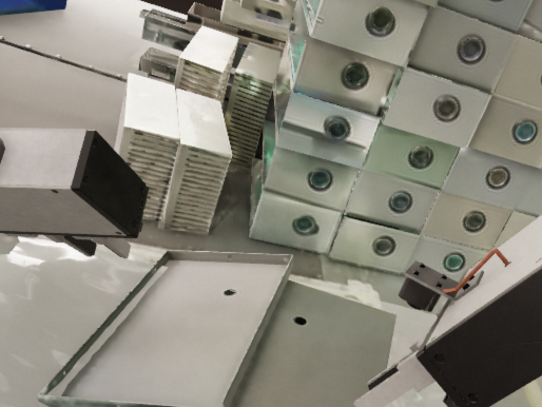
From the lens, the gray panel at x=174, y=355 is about 506 mm away.
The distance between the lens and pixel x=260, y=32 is 1065 mm.
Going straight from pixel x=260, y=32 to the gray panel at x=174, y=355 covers 707 mm.
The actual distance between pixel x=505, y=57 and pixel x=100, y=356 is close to 508 mm.
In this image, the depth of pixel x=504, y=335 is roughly 270 mm.
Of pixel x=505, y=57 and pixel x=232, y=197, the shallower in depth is pixel x=505, y=57.
